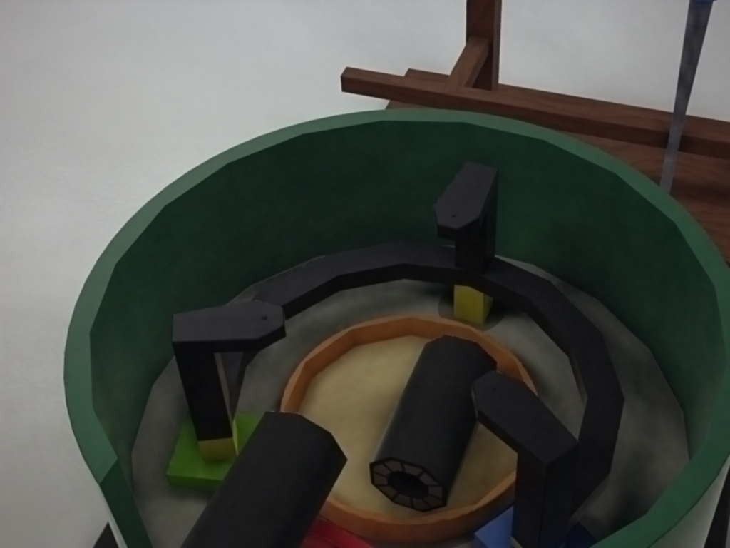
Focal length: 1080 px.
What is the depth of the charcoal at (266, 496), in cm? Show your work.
True span ≈ 2.2 cm
Endpoints: (227, 472), (312, 525)
Span in pixels = sqrt((312 - 227)^2 + (525 - 472)^2) = 100 px
Distance from the camera = focal length * true span / span in pixels = 1080 * 2.2 / 100 = 23.8 cm
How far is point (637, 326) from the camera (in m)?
0.340
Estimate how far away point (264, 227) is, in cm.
35.5
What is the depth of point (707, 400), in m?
0.287
